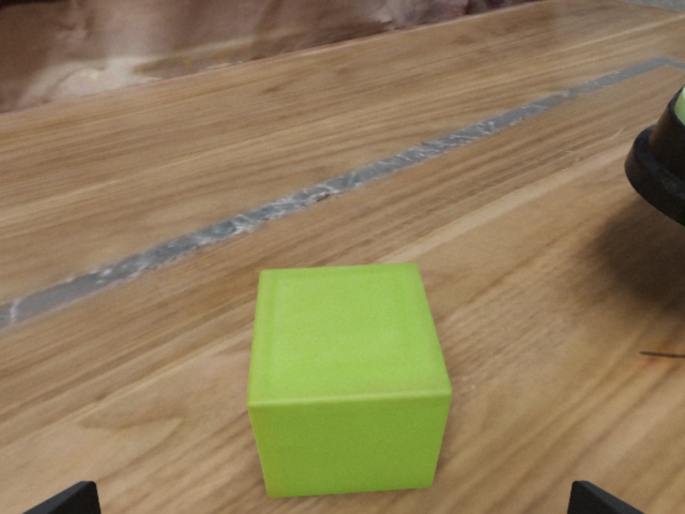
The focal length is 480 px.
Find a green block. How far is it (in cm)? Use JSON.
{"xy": [367, 378], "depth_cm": 13.0}
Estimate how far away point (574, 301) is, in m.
0.227
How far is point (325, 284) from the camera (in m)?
0.160
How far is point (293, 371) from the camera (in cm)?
13.2
